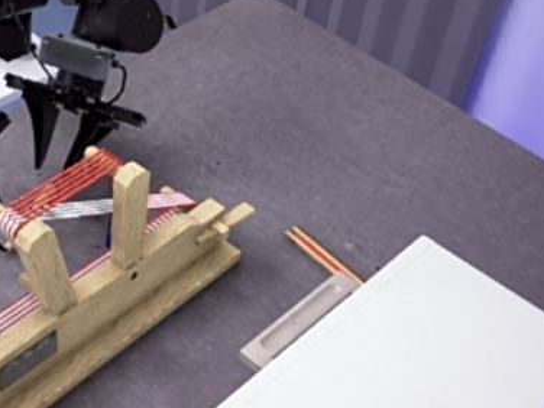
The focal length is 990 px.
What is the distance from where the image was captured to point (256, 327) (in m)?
1.043

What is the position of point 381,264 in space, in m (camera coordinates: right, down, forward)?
(0.122, 0.068, 1.142)

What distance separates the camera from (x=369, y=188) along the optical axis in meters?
1.235

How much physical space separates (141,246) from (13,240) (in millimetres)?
154

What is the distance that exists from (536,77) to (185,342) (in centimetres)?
131.4

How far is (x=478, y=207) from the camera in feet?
4.065

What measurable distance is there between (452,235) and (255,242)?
23.6 cm

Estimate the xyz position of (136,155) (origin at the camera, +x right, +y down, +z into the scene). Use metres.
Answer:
(-0.167, -0.060, 1.217)

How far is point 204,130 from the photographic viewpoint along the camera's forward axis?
1272 mm

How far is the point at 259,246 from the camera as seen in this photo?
113.3 centimetres

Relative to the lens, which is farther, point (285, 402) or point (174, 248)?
point (174, 248)

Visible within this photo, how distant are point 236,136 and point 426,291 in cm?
49.5

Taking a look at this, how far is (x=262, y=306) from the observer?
3.501 ft

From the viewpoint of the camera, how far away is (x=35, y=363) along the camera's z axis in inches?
35.65

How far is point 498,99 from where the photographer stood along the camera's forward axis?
218.8 cm

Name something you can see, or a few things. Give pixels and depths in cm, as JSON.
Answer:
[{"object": "loom", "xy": [90, 333], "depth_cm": 97.3}, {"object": "warp", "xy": [13, 229], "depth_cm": 83.4}, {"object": "grey metal bracket", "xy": [6, 379], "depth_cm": 87.9}, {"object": "shuttle", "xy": [330, 265], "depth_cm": 111.8}]
